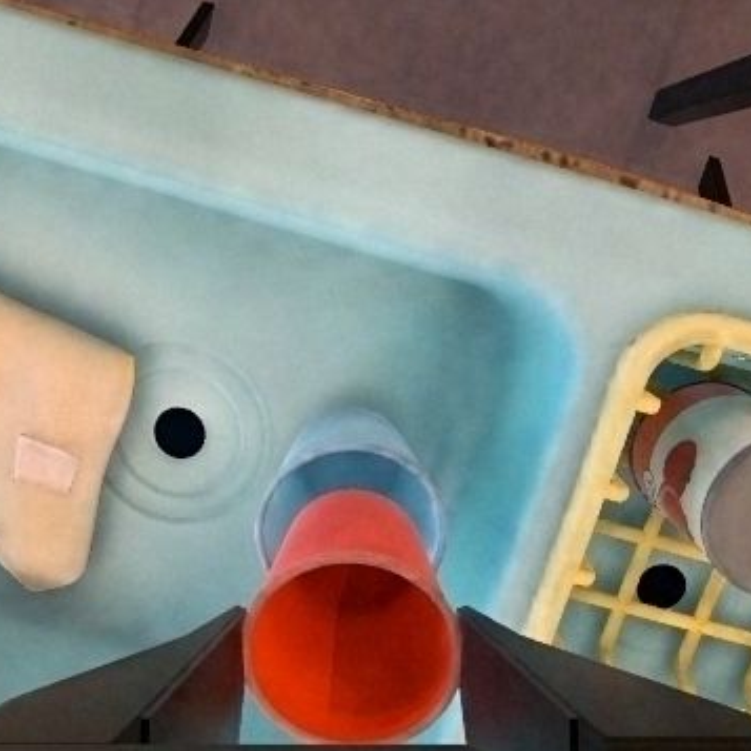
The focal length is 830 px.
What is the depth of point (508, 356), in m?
0.26
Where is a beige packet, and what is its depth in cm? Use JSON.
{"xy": [7, 392], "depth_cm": 25.8}
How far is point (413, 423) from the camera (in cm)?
27.7
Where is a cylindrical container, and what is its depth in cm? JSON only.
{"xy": [724, 417], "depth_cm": 22.6}
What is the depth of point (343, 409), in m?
0.27
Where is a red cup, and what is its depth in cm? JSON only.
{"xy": [392, 659], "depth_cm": 18.4}
